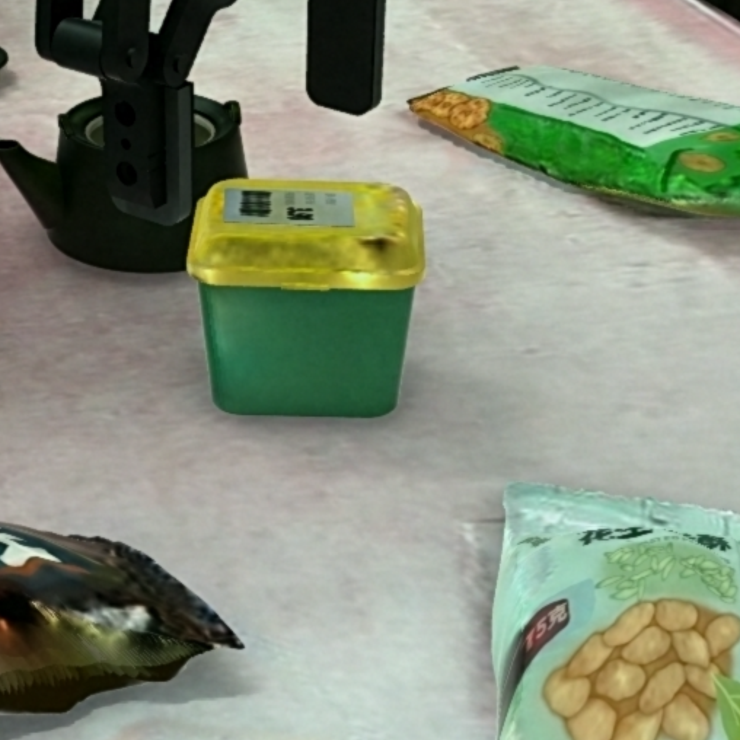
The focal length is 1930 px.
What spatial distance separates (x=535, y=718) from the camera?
0.543 meters

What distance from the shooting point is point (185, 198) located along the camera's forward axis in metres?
0.491

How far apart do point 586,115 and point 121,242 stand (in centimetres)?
26.0

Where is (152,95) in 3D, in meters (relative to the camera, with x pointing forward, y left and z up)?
(0.473, 0.053, 0.067)

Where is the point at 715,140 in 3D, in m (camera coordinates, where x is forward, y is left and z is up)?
(0.943, -0.169, 0.112)

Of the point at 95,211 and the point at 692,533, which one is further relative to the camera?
the point at 95,211

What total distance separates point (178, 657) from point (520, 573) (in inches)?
4.53

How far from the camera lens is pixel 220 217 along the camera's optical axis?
28.79 inches

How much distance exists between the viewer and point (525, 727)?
1.776 ft

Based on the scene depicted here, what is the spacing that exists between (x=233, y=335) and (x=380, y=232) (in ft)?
0.224

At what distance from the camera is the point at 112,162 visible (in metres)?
0.486

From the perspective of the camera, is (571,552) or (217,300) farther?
(217,300)

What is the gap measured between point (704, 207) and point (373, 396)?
25.5 centimetres

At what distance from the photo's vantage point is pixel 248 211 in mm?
736

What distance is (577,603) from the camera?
586 millimetres

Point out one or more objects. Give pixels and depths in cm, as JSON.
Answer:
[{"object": "green snack pack", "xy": [650, 143], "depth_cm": 94.0}, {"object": "yellow-lidded box", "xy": [322, 260], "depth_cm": 71.7}]

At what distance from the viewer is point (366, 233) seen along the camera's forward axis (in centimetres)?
72.3
